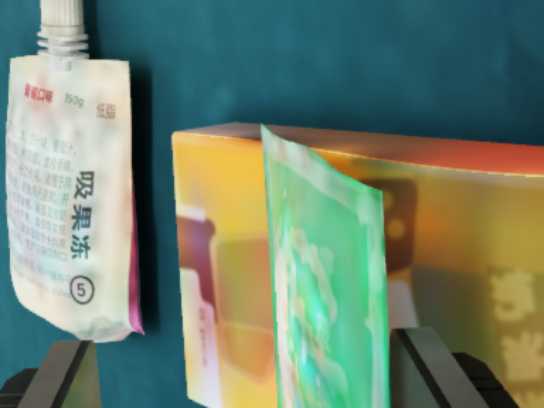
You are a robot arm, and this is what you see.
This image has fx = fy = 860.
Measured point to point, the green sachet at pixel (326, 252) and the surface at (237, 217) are 7.3 centimetres apart.
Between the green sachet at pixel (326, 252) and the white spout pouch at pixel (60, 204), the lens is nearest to the green sachet.
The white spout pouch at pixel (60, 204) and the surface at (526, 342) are 17.9 centimetres apart.
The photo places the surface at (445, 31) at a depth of 21.2 centimetres.
